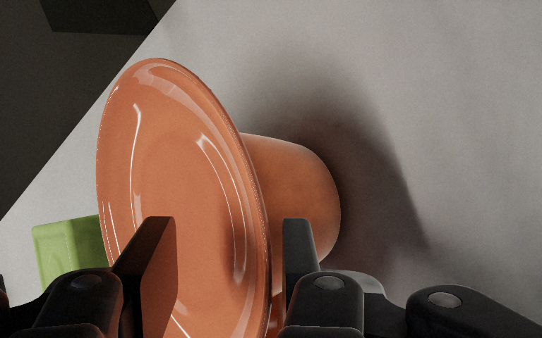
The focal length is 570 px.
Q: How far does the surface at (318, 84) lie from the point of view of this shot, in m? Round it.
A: 0.18 m
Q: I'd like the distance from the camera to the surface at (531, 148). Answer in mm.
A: 130 mm
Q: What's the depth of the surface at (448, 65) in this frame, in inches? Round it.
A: 6 in
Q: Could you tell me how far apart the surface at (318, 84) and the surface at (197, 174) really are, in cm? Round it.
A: 5 cm
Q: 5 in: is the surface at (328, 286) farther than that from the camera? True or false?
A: false
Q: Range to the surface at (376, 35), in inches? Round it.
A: 6 in
